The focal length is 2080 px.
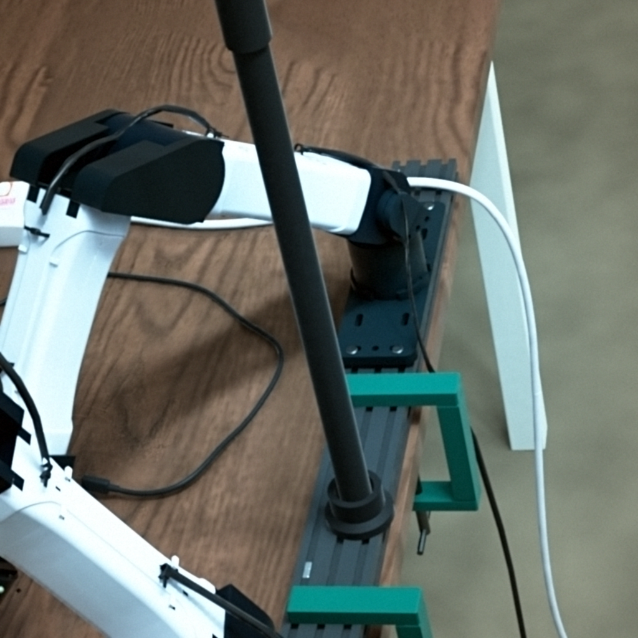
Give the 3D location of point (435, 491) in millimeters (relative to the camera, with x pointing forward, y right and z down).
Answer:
(1766, 99, 146)

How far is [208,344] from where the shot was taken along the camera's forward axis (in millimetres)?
1834

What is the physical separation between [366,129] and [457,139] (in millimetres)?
96

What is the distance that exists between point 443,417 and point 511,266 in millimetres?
861

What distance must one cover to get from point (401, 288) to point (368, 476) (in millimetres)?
227

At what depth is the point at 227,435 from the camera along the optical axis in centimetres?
173.9

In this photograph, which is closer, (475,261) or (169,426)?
(169,426)

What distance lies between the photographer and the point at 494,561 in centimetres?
259.1

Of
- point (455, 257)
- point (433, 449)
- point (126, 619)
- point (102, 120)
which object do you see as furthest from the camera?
point (433, 449)

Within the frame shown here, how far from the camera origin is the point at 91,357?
1.849m

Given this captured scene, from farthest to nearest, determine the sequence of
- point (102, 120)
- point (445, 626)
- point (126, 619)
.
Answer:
point (445, 626), point (102, 120), point (126, 619)

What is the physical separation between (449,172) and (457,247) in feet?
0.233

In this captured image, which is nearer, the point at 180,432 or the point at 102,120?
the point at 102,120

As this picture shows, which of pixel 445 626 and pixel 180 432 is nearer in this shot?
pixel 180 432

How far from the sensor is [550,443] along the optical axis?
273.3cm

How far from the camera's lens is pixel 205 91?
214.7cm

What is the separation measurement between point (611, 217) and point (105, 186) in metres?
1.767

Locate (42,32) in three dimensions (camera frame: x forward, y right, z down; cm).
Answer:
(229.9, -30.5, -31.7)

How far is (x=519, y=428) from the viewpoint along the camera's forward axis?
270.5 centimetres

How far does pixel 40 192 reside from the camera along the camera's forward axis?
4.724 ft

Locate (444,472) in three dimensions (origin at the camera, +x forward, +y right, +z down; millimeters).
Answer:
(2727, 165, 201)

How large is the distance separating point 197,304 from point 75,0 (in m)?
0.596

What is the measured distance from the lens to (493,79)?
2393 millimetres
